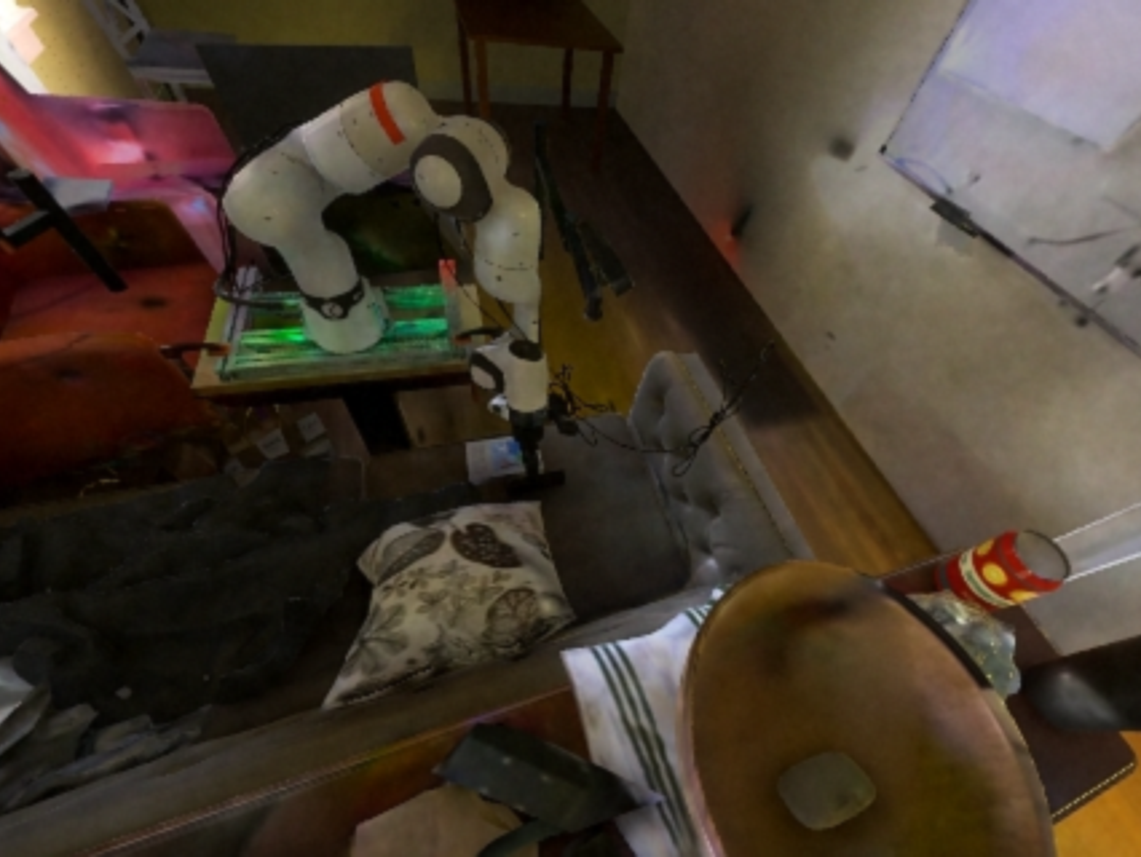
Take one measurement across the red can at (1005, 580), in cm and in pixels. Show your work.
Real span ≈ 7.3 cm
Opposite edges: (991, 538), (1014, 605)
Apparent span = sqrt((1014 - 991)^2 + (605 - 538)^2) = 71 px
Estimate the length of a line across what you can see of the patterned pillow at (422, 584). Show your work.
Real span ≈ 30.0 cm
Opposite edges: (404, 522), (449, 672)
Apparent span = sqrt((449 - 404)^2 + (672 - 522)^2) = 157 px
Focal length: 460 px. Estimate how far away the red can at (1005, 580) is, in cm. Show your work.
Distance = focal length * real span / apparent span = 460 * 7.3 / 71 = 47.3 cm
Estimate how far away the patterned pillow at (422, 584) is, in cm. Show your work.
Distance = focal length * real span / apparent span = 460 * 30.0 / 157 = 87.9 cm
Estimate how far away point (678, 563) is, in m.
1.20
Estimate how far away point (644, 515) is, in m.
1.27
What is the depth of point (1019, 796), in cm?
34.2
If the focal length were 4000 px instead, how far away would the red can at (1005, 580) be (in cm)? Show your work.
Distance = focal length * real span / apparent span = 4000 * 7.3 / 71 = 411.3 cm
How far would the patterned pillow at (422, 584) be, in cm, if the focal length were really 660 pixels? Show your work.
Distance = focal length * real span / apparent span = 660 * 30.0 / 157 = 126.1 cm
